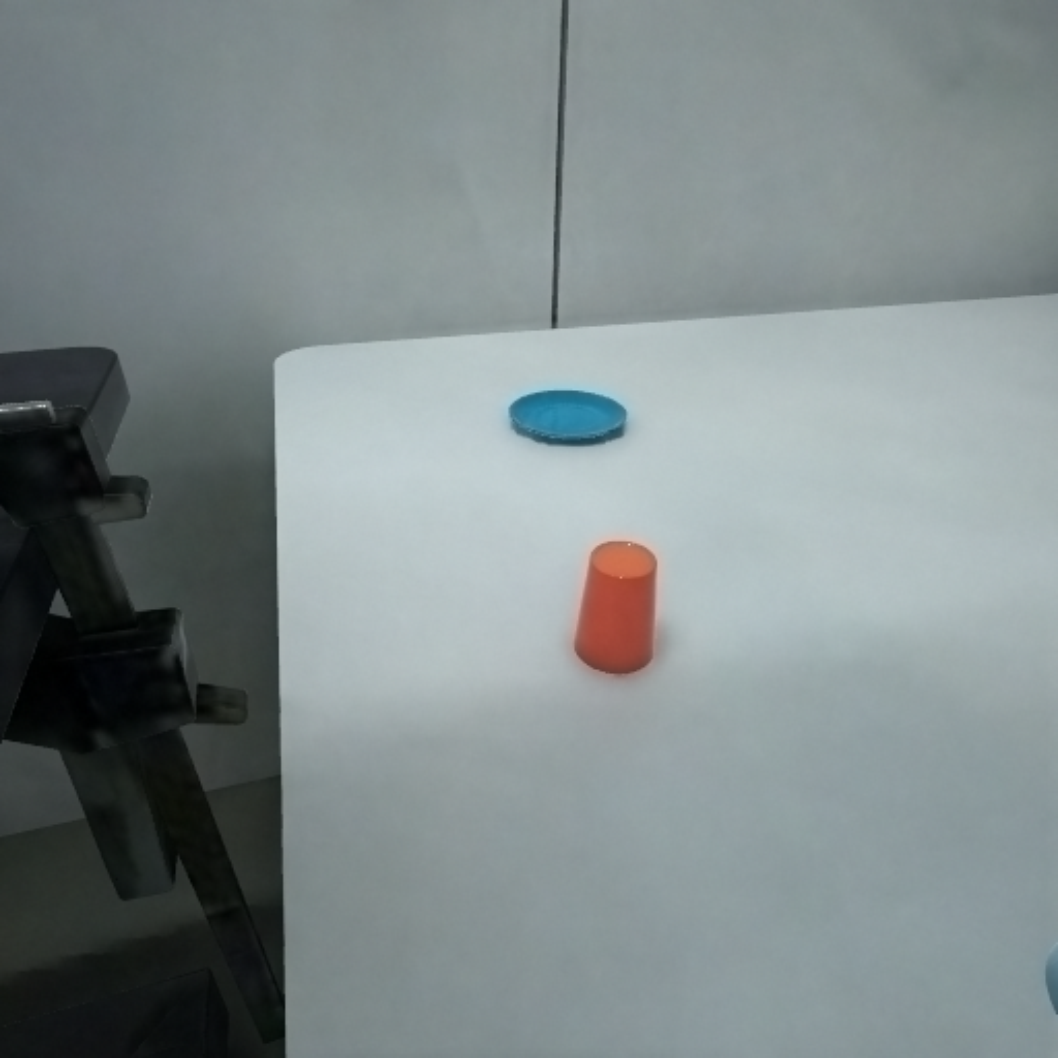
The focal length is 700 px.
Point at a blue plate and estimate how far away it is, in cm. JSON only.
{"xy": [600, 420], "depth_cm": 58.7}
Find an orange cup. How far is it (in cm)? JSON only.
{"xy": [602, 620], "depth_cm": 32.4}
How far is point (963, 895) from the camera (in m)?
0.25
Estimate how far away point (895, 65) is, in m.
0.79
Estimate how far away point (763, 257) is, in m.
0.86
